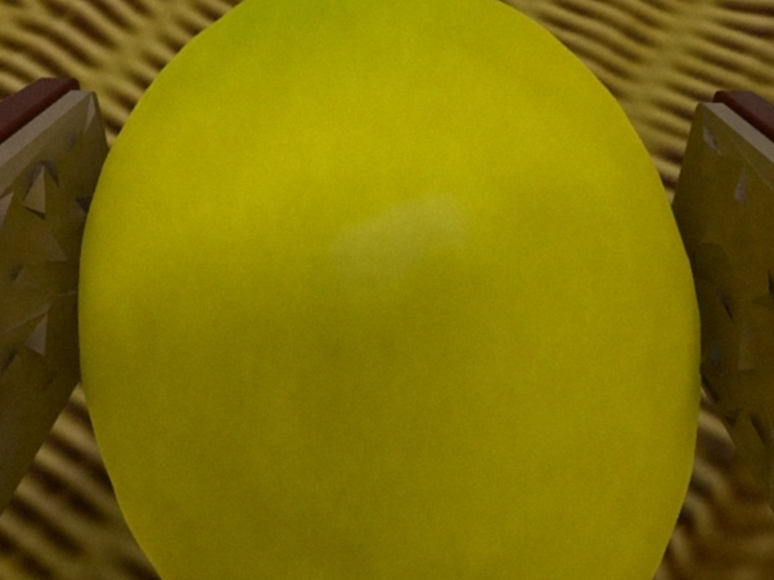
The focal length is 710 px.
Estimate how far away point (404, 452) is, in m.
0.044
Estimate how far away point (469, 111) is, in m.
0.046
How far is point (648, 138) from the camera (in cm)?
14.9
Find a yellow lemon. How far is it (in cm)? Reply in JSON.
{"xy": [513, 346], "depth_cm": 4.4}
